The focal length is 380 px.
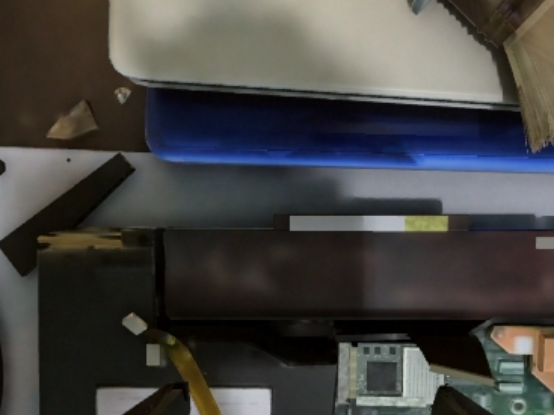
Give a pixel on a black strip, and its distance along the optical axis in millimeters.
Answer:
(85, 199), 212 millimeters

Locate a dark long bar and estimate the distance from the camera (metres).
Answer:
(468,263), 0.169 metres

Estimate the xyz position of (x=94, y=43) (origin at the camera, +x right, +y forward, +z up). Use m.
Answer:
(-0.097, 0.223, 0.087)

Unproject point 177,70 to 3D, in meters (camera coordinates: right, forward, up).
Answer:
(-0.038, 0.158, 0.053)

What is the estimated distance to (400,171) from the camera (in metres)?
0.20

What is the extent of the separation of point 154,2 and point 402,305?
0.17 m

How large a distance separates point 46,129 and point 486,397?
27.5cm

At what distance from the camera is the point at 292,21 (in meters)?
0.15

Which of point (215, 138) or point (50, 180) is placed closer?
point (215, 138)

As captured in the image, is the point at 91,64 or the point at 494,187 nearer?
the point at 494,187

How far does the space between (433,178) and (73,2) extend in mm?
218

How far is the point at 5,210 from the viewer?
0.22 meters

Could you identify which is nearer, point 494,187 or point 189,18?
point 189,18

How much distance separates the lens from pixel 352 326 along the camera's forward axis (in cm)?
18.8

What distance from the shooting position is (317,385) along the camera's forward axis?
0.549ft

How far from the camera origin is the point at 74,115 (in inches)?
8.57

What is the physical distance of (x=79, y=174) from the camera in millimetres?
217

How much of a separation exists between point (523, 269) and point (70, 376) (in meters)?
0.22

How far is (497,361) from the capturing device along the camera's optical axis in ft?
0.58
